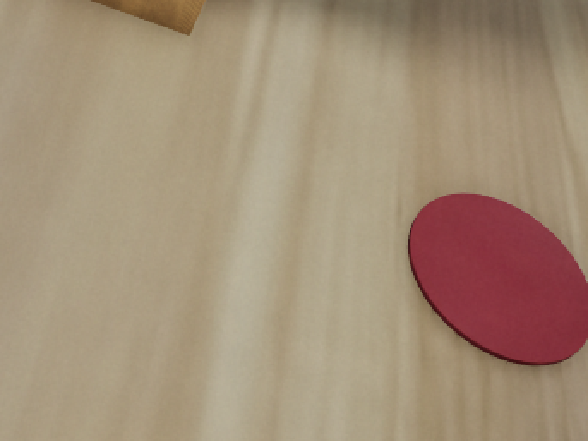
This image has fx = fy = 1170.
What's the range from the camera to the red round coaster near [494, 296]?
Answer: 49.5 cm, roughly.
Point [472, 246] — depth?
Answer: About 51.0 cm.
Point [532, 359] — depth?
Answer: The camera is 48.0 cm from point [532, 359].
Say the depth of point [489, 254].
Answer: Estimated at 51.0 cm.
